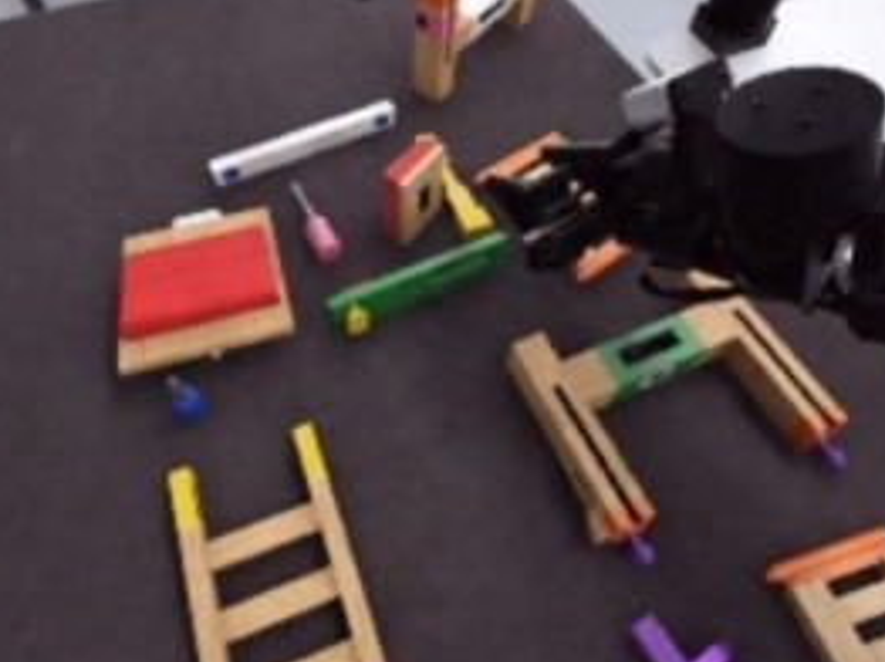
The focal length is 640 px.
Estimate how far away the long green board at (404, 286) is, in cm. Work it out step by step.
Actual size ≈ 14.5 cm
Opposite edges: (331, 320), (509, 238)
Apparent size = sqrt((509 - 331)^2 + (320 - 238)^2) = 196 px
Depth = focal length * actual size / apparent size = 640 * 14.5 / 196 = 47.3 cm
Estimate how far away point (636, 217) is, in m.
0.36
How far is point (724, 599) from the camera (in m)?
0.37
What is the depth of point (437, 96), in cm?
60.9
